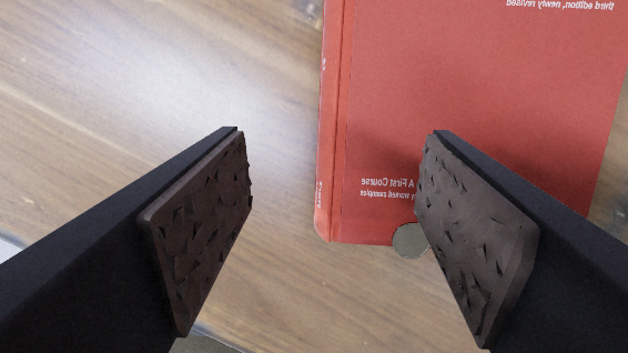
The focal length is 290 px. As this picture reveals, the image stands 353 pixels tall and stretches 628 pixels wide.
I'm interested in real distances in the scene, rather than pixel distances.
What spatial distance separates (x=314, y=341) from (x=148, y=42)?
0.855 ft

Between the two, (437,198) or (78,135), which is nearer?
(437,198)

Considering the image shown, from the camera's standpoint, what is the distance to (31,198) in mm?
233

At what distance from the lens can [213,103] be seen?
208mm

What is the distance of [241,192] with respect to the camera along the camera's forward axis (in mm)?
79

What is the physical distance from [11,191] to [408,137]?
11.87 inches

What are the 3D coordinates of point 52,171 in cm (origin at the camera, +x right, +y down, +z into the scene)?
(-20.0, -0.4, 22.7)

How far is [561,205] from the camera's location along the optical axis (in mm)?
40

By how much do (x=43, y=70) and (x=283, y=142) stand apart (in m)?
0.177

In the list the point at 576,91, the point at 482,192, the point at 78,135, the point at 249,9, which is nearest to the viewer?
the point at 482,192

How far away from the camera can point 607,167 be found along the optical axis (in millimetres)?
197

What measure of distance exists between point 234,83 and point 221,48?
0.080 ft

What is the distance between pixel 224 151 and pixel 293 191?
0.152 m

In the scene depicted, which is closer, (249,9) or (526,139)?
(526,139)

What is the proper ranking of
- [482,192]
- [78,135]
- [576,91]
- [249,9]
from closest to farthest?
[482,192], [576,91], [249,9], [78,135]

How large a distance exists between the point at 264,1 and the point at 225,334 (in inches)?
10.19

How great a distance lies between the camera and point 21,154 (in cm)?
22.6

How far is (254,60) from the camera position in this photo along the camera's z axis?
0.659ft

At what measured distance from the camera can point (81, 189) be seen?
0.228 m

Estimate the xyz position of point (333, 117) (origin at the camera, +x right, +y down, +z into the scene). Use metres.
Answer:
(0.012, -0.034, 0.168)

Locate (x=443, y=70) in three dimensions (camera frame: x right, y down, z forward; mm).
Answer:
(72, -59, 159)

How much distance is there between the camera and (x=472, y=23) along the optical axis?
0.153m

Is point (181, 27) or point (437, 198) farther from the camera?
point (181, 27)
